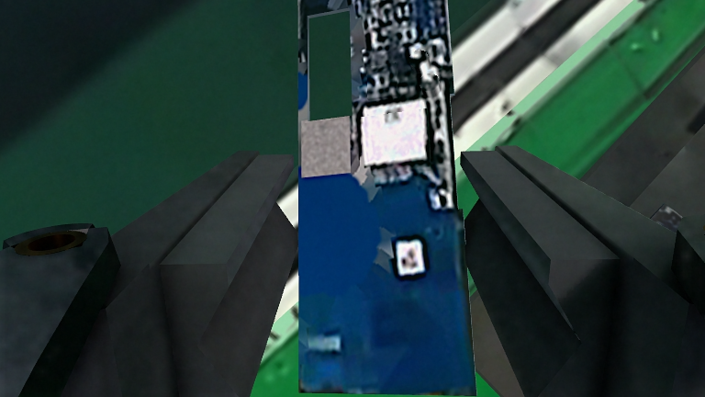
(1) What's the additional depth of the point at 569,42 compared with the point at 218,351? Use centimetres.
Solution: 13.5 cm
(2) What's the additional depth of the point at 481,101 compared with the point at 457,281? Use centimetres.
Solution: 9.1 cm
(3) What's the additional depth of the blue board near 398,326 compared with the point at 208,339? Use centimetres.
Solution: 4.3 cm
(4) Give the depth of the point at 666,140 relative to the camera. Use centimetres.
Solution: 17.5 cm
